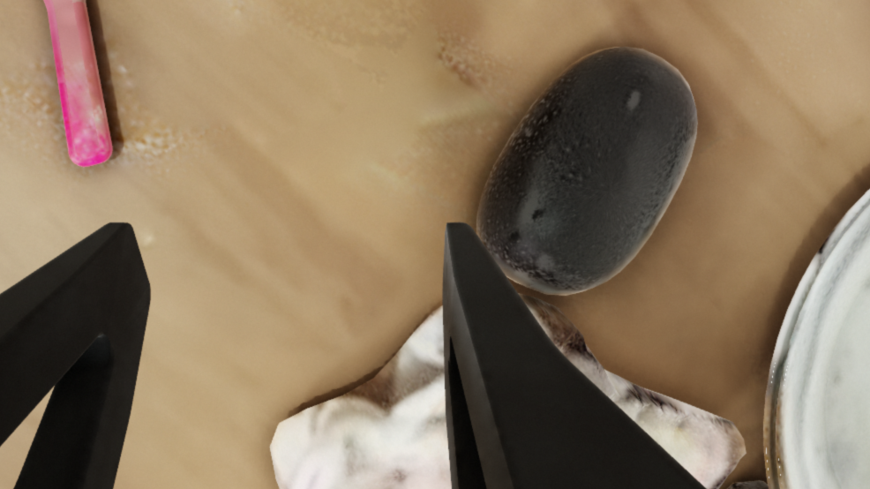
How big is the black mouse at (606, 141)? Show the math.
Physical size: about 9.4 cm
Edge pixels: (521, 284), (658, 56)
Apparent size = sqrt((658 - 521)^2 + (284 - 56)^2) = 266 px
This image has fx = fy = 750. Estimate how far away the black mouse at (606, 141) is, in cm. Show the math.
Distance = focal length * physical size / apparent size = 750 * 9.4 / 266 = 26.5 cm
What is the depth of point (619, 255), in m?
0.256
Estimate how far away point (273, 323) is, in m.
0.273
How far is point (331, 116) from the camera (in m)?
0.271
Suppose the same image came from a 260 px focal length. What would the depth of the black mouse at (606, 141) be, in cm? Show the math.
Distance = focal length * physical size / apparent size = 260 * 9.4 / 266 = 9.2 cm
